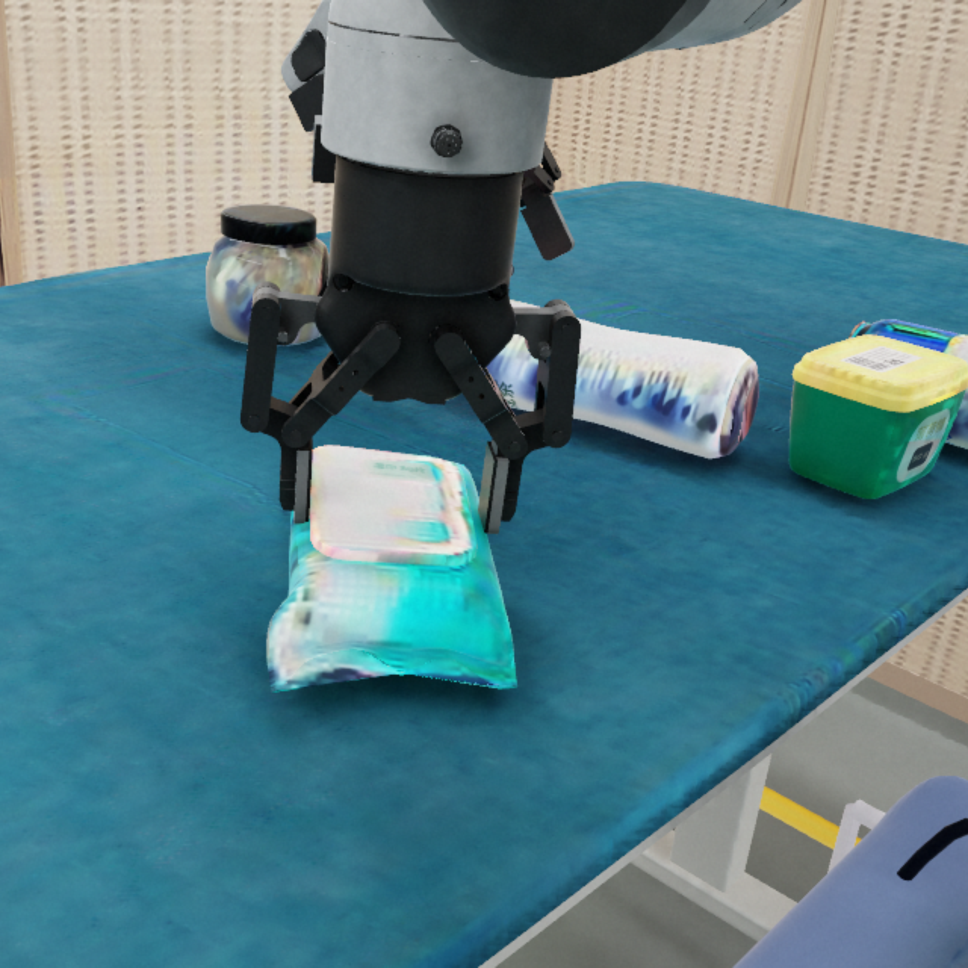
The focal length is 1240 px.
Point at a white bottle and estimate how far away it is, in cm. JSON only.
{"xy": [678, 415], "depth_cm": 71.0}
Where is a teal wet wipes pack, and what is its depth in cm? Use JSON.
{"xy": [419, 599], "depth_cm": 49.7}
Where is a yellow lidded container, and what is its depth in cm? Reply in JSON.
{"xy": [885, 390], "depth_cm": 66.0}
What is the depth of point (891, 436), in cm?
66.6
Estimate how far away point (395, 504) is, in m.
0.549
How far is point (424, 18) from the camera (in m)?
0.433
